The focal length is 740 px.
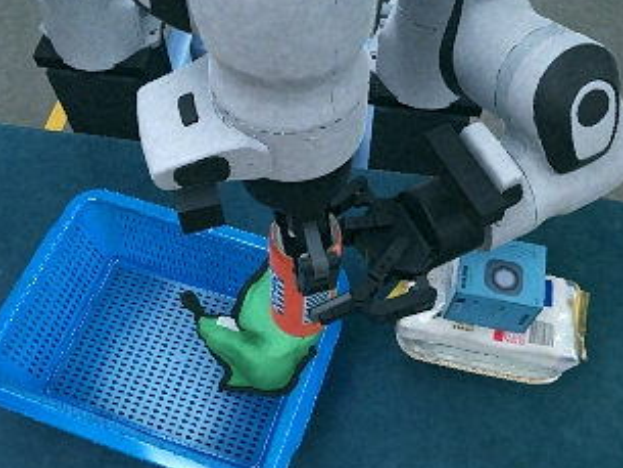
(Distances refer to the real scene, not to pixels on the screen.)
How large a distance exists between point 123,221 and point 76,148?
212 mm

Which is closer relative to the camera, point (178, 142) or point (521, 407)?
point (178, 142)

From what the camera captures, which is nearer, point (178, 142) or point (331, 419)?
point (178, 142)

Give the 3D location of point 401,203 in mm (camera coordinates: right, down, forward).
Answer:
(81, -28, 661)

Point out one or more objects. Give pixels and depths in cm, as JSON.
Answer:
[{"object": "blue basket", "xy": [97, 221], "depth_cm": 90.2}]

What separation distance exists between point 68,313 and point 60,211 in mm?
169

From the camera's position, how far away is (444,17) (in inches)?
36.17

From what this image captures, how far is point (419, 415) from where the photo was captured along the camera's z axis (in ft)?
2.809

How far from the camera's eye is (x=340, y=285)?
0.821 metres

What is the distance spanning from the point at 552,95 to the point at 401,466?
45.4 centimetres

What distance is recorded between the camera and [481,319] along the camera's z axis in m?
0.769

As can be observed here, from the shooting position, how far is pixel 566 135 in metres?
0.597

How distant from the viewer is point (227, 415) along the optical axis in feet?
2.797

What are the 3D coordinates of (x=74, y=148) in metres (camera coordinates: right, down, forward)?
(-0.336, -0.122, 1.044)

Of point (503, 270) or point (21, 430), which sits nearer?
point (503, 270)

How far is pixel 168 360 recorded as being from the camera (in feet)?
2.924

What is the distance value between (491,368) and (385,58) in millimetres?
469

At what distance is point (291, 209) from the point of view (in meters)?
0.457
